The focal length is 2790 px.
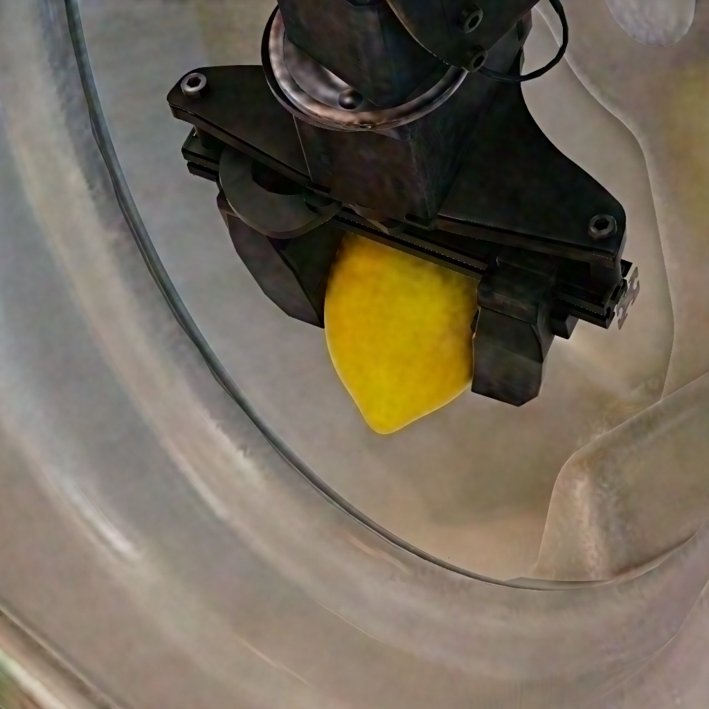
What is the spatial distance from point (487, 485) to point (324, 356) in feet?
0.178

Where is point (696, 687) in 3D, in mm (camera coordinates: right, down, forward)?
(60, 59, 494)

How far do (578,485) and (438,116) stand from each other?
0.094m

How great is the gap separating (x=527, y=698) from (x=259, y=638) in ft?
0.253

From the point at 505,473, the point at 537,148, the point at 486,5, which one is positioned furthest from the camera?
the point at 505,473

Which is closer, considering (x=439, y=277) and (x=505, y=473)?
(x=439, y=277)

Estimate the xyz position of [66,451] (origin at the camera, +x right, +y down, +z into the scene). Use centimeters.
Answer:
(-6.7, 2.2, 64.9)

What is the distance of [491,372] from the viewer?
59.5cm

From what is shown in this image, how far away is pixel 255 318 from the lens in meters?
0.667

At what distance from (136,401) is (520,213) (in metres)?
0.142

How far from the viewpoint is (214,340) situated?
66.0 centimetres

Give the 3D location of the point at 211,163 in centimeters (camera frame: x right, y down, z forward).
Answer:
(-3.0, -4.1, 59.2)

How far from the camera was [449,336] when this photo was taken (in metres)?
0.596

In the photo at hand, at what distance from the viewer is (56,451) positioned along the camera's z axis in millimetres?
649

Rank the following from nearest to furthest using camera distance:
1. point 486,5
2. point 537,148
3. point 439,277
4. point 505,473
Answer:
point 486,5 → point 537,148 → point 439,277 → point 505,473

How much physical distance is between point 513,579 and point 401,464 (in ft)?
0.189

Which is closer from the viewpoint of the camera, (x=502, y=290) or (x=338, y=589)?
(x=502, y=290)

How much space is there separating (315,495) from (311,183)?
0.097 m

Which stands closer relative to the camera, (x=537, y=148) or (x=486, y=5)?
(x=486, y=5)

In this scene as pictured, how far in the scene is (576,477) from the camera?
0.588m

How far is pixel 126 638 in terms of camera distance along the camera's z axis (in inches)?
25.40

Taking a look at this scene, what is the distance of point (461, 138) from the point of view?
21.76 inches

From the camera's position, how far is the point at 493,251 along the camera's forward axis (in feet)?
1.868
